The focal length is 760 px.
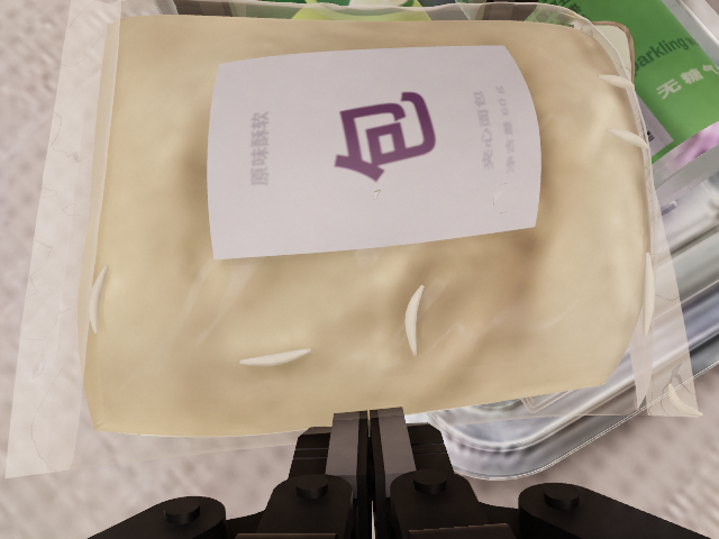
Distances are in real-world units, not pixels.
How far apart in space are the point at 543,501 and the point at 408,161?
64mm

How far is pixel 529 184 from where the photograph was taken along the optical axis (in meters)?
0.14

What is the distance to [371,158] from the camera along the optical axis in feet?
0.46

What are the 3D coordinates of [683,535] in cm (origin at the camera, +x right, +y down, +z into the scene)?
(4.1, 3.4, 9.7)

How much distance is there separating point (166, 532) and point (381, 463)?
0.04m

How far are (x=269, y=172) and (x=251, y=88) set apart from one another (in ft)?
0.06

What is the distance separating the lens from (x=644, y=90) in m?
0.24

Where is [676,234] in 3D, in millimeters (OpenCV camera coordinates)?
(117, -13, 279)

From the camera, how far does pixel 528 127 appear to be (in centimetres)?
14.4

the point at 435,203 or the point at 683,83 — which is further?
the point at 683,83

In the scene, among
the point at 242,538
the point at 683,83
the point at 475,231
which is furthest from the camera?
the point at 683,83

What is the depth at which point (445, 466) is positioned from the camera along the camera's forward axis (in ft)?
0.43

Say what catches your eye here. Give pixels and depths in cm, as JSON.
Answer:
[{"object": "plastic food bag", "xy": [500, 158], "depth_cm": 14.1}]

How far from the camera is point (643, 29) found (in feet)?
0.80

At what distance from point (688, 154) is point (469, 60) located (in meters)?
0.12

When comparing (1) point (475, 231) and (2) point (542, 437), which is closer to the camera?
(1) point (475, 231)

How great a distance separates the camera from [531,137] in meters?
0.14

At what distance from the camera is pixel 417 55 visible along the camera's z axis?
5.95 inches
